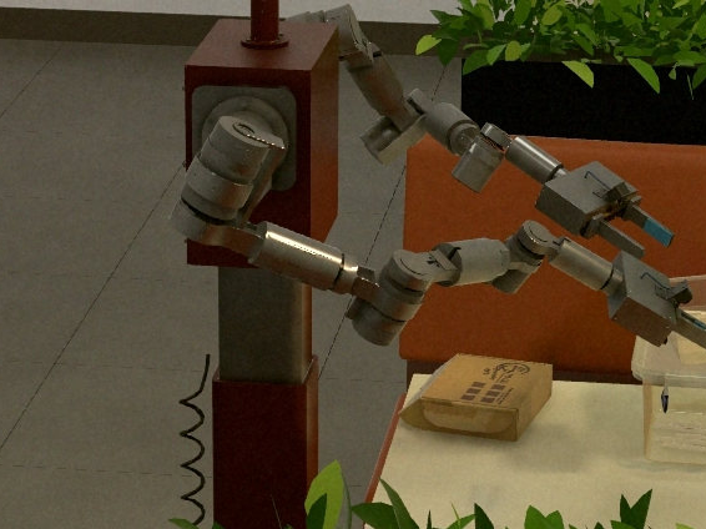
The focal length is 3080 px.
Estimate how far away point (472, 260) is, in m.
4.164
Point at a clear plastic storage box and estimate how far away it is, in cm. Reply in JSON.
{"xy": [702, 409], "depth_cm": 438.4}
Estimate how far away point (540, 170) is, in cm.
462.7
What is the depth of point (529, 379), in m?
4.599
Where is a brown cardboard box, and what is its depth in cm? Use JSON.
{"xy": [459, 389], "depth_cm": 455.9}
